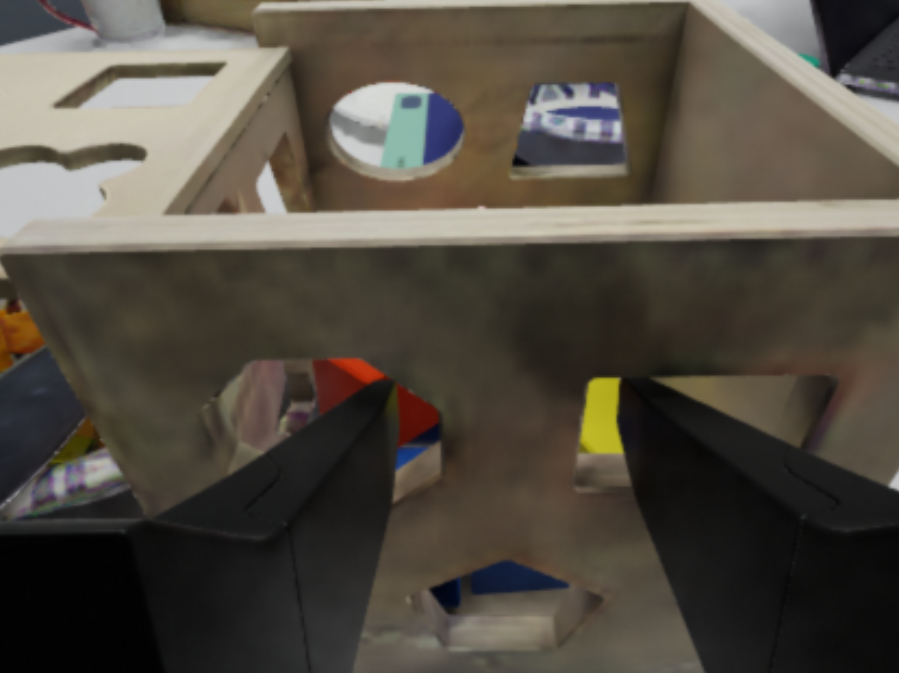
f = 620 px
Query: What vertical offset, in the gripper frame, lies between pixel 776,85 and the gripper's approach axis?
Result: 2.2 inches up
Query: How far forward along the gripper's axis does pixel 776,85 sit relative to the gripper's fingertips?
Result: 1.6 inches
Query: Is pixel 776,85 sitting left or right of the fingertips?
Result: right
